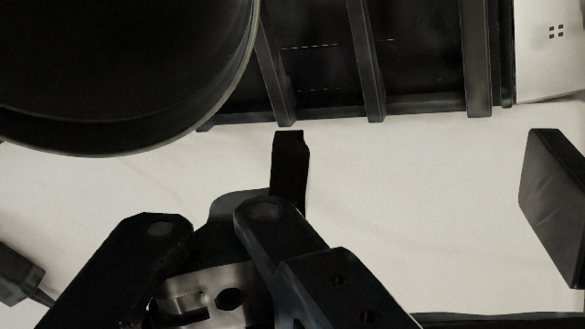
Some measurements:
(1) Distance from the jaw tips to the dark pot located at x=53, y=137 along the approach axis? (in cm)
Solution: approximately 13 centimeters
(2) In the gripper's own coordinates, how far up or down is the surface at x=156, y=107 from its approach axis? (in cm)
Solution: down by 4 centimeters
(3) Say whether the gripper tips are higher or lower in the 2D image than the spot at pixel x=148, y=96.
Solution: lower
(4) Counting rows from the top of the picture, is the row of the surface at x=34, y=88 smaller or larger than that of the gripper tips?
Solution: smaller
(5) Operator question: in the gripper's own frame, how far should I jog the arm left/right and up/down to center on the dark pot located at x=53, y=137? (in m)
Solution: left by 0.14 meters, down by 0.05 meters
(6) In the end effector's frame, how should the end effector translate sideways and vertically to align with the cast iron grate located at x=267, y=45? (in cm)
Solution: left by 4 centimeters, down by 4 centimeters
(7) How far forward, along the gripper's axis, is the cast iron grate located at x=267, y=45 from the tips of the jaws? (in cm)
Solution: approximately 24 centimeters
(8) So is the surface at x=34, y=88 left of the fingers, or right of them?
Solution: left
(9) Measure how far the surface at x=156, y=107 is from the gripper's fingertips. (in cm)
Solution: approximately 16 centimeters
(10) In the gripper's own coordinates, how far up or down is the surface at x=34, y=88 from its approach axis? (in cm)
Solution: down by 3 centimeters
